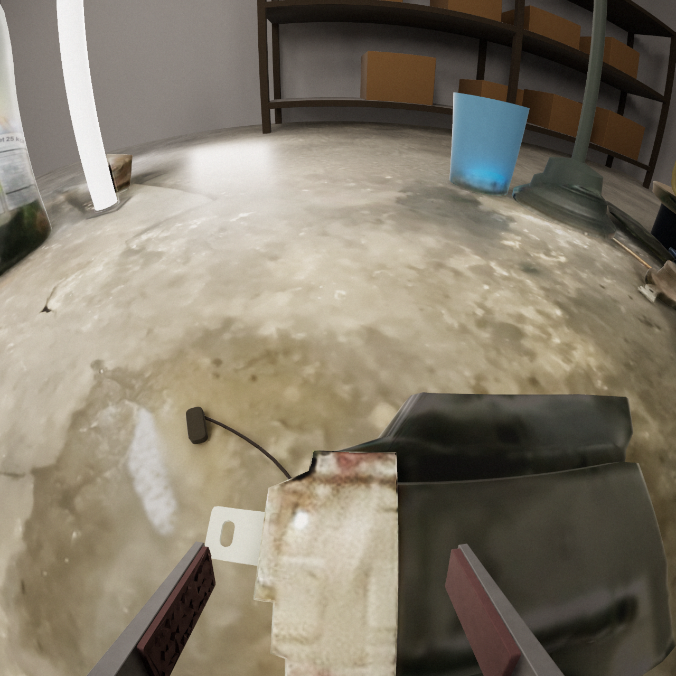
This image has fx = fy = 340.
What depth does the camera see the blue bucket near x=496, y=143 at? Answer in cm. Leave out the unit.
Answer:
74.1
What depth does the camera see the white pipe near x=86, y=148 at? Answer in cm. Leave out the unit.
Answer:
66.5
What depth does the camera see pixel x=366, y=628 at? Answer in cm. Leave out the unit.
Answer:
9.8
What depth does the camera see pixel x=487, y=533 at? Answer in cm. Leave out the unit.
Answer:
12.8
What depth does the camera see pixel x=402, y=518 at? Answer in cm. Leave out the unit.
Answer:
13.5
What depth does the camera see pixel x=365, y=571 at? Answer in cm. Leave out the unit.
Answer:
11.5
